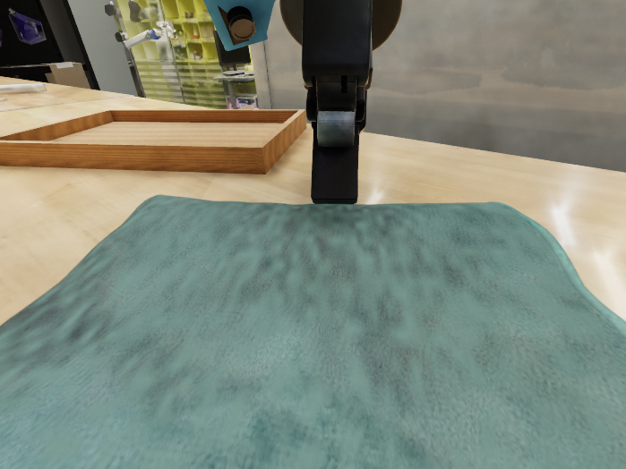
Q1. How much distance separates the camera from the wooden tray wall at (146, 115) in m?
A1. 0.480 metres.

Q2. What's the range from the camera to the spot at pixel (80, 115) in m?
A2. 0.608 metres.

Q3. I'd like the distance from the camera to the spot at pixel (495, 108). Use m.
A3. 0.431 metres.

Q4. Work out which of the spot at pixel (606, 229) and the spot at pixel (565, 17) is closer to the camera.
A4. The spot at pixel (606, 229).

